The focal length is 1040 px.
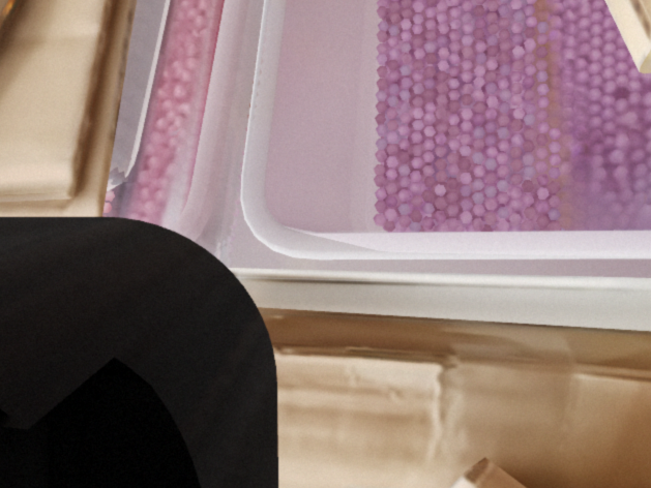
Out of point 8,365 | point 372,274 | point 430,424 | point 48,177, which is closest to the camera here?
point 8,365

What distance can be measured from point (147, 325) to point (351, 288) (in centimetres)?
22.4

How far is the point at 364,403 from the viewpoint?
22.6 cm

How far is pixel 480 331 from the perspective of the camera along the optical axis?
0.245 m

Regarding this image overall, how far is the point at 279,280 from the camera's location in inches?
9.84

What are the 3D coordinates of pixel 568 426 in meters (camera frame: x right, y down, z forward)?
(0.051, 0.038, 0.215)

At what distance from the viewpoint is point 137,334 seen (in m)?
0.024

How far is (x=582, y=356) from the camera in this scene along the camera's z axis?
22.6 centimetres

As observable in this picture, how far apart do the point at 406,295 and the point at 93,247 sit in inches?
8.72

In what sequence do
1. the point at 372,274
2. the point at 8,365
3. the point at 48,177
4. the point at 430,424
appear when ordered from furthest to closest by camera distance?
the point at 372,274, the point at 430,424, the point at 48,177, the point at 8,365

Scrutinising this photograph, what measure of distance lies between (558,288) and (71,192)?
4.23 inches

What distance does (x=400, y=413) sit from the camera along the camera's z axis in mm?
224

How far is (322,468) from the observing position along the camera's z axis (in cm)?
22.6

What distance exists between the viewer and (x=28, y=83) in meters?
0.205

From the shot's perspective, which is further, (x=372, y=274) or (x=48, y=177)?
(x=372, y=274)

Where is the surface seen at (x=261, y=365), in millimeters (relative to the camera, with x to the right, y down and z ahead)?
(-2, 4, 34)

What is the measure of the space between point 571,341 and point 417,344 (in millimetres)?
36

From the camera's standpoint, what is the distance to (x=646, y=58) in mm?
228

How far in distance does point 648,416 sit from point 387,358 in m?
0.057

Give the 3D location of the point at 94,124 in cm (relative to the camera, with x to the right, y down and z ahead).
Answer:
(-4.4, -2.3, 20.2)

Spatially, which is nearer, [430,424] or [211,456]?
[211,456]

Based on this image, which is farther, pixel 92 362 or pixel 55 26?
pixel 55 26
